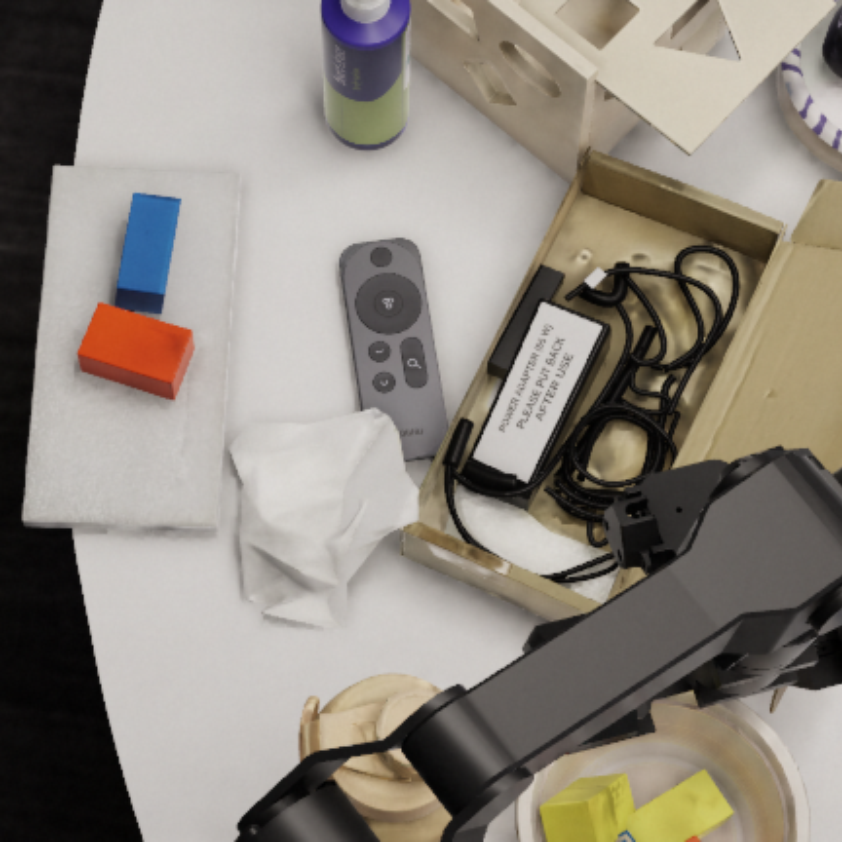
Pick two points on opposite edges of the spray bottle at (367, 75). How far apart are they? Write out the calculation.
Real size ≈ 5.0 cm
Edges: (323, 75), (408, 75)
Size in the image = 408 - 323 = 85 px
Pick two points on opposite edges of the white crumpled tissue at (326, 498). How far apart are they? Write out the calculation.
Real size ≈ 12.2 cm
Edges: (318, 421), (340, 629)
Size in the image = sqrt((340 - 318)^2 + (629 - 421)^2) = 209 px
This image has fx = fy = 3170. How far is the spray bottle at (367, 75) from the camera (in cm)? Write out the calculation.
Depth = focal length * real size / size in the image = 3170 * 5.0 / 85 = 186.5 cm
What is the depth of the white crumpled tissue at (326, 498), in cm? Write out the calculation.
Depth = focal length * real size / size in the image = 3170 * 12.2 / 209 = 185.0 cm
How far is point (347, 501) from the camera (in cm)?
181.9
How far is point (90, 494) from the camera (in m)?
1.835
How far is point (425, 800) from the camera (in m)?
1.530
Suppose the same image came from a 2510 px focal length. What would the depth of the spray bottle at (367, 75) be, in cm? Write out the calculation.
Depth = focal length * real size / size in the image = 2510 * 5.0 / 85 = 147.6 cm
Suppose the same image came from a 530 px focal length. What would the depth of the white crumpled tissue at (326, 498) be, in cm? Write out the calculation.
Depth = focal length * real size / size in the image = 530 * 12.2 / 209 = 30.9 cm
